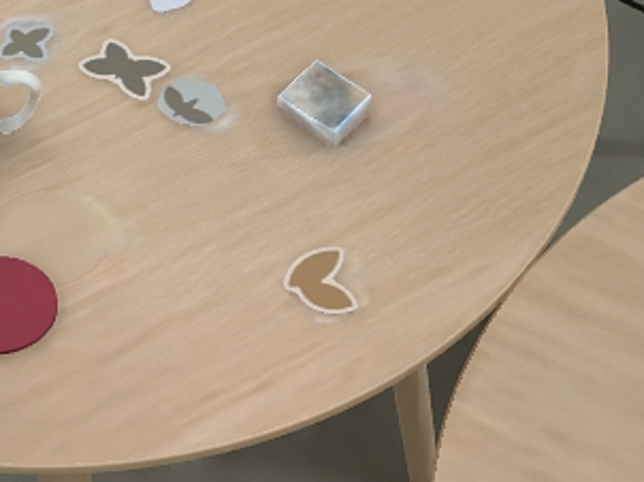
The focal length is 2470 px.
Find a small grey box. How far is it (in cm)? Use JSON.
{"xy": [323, 111], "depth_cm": 201.5}
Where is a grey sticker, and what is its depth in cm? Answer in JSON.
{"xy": [207, 99], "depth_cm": 204.1}
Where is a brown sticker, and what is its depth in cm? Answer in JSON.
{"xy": [323, 293], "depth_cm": 192.7}
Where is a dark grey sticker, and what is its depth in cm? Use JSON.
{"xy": [135, 77], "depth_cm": 205.3}
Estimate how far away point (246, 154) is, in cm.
201.1
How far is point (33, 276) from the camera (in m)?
1.926
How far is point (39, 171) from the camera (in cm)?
199.4
